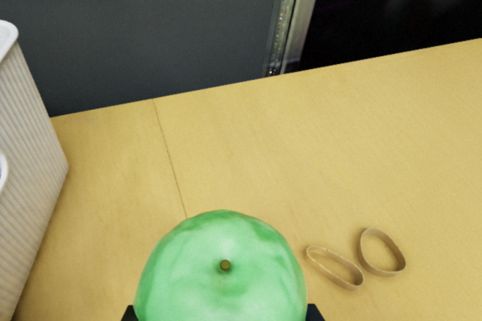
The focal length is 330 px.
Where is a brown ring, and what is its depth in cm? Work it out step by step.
Position in the image: (397, 250)
Endpoints: (365, 270), (394, 241)
Apparent size = √((394 - 365)² + (270 - 241)²) = 41 px
True size ≈ 4.0 cm
Depth = focal length · true size / apparent size = 330 · 4.0 / 41 = 32.2 cm
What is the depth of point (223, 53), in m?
0.479
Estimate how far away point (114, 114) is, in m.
0.430
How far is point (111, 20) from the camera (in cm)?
40.0
